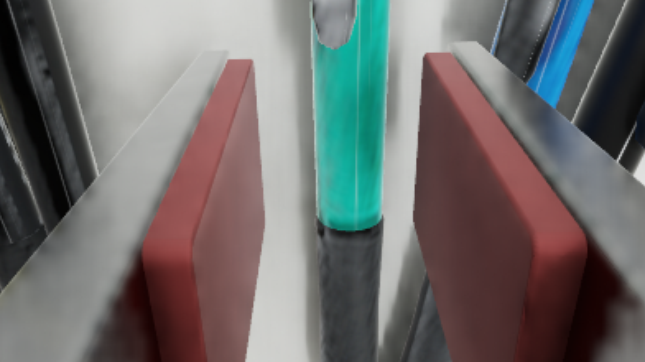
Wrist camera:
Looking at the image, how far left or right of the fingertips is the green click pen @ (361, 64) in millimetres? Leave out the unit. Use signs: + is right.
3

Looking at the image, how far left or right of the fingertips is the spot at pixel (576, 35) in millimetres? Leave out the unit. Count right as positive.
30

Along the gripper's pointing direction, how far is the fingertip plane from the green click pen @ (361, 64) in millimetres? Leave out the unit.
6

how far do the fingers have to go forward to get to the spot at pixel (576, 35)
[millimetres] Leave out the unit.
7

